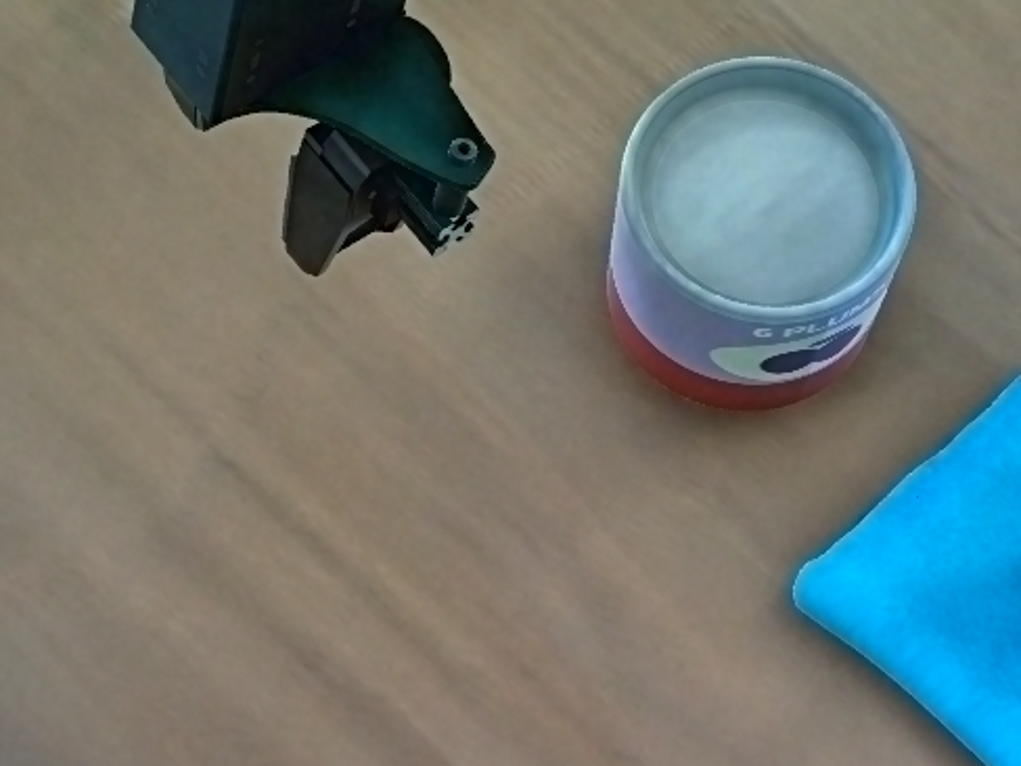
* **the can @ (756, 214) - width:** 6.4 centimeters
